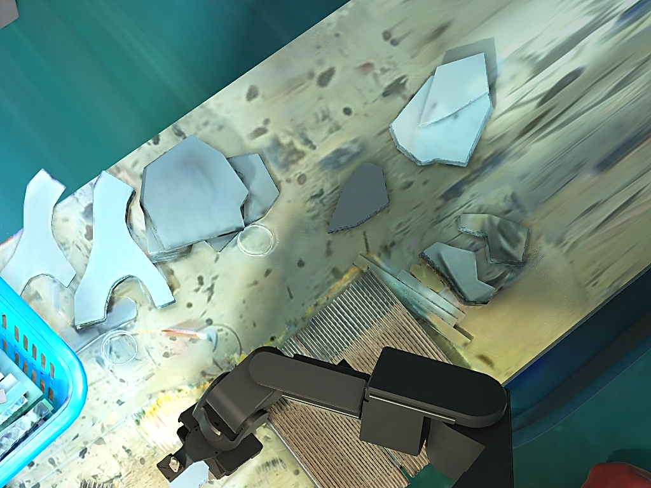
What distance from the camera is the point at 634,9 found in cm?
243.4

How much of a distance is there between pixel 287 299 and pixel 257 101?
0.317 m

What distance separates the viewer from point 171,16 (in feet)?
11.163

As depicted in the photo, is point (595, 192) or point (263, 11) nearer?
point (595, 192)

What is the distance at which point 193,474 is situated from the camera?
208.6 centimetres

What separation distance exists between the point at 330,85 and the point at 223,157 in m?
0.218

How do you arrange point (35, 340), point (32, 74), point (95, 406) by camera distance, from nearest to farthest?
point (35, 340), point (95, 406), point (32, 74)

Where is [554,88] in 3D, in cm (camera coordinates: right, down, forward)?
(35.0, -23.9, 237.8)

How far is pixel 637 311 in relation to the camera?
2894mm

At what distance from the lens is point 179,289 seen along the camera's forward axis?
7.304 feet

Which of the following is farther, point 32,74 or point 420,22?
point 32,74

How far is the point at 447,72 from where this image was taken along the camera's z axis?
7.709ft

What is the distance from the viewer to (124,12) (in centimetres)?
339.8

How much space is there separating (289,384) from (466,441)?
0.231 meters

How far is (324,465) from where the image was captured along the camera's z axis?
6.987ft

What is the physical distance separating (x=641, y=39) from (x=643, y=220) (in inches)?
11.94

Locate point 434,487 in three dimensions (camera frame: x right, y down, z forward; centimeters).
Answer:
(21.6, 48.4, 307.9)
